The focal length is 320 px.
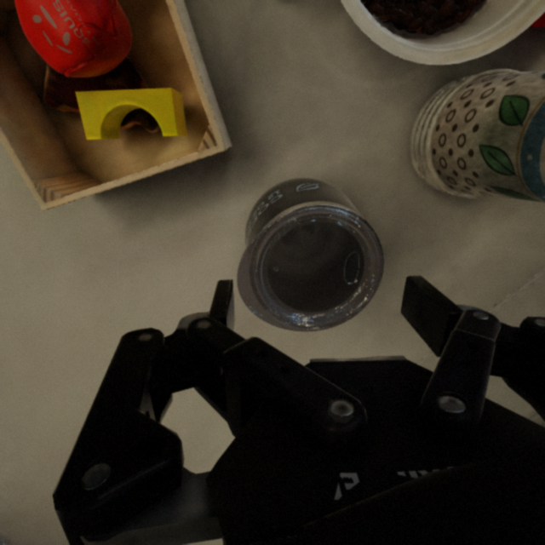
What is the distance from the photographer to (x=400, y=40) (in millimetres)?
195

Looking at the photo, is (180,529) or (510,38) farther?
(510,38)

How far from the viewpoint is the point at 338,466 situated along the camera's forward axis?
6.7 cm

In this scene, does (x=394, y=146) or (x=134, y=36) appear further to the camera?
(x=394, y=146)

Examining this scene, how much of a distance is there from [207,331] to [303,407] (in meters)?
0.047

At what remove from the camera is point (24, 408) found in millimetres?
366

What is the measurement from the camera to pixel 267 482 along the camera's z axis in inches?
2.51

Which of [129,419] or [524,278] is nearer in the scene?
[129,419]

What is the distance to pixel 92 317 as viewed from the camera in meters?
0.324

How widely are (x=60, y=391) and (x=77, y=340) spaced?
2.97 inches

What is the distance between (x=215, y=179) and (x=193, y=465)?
360 mm

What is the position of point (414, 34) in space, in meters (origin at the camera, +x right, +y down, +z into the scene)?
(0.100, -0.168, 0.228)

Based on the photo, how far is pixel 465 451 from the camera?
0.230 feet

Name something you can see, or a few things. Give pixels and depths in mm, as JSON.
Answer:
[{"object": "clear lid", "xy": [298, 235], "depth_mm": 182}, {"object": "yellow arch block", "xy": [99, 113], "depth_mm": 209}]

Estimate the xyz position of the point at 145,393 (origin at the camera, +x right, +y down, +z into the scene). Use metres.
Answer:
(-0.034, 0.033, 0.087)

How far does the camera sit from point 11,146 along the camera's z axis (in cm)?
20.2

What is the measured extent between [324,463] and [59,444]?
1.488ft

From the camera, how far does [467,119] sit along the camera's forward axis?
0.674 feet
